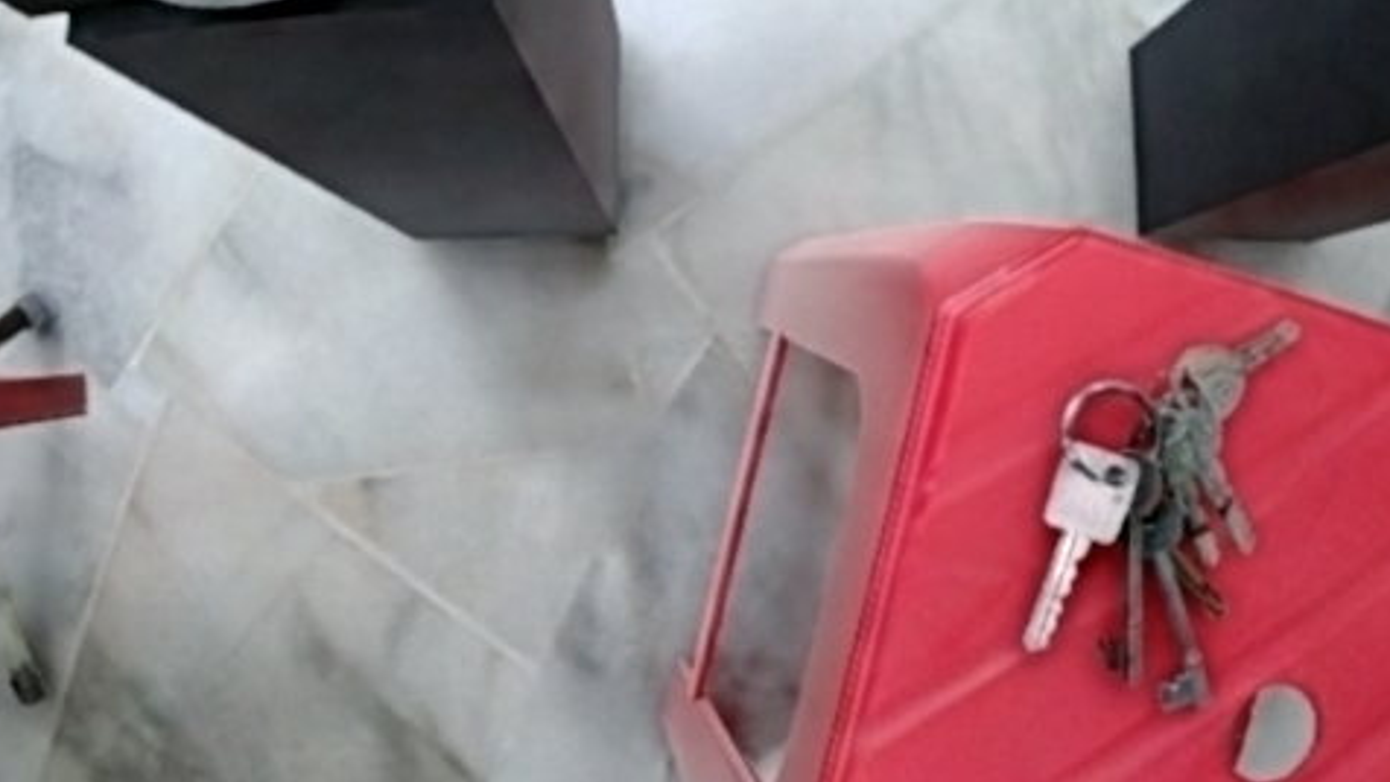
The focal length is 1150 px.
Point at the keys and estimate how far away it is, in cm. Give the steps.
Position in the image: (1087, 500)
Edges: (1118, 671), (1161, 415)
Size in pixels = sqrt((1161 - 1118)**2 + (671 - 415)**2) = 260 px
Physical size ~ 7.5 cm
Depth = focal length * physical size / size in pixels = 1150 * 7.5 / 260 = 33.2 cm
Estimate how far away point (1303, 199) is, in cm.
62.4
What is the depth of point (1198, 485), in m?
0.333
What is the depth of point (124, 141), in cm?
70.0
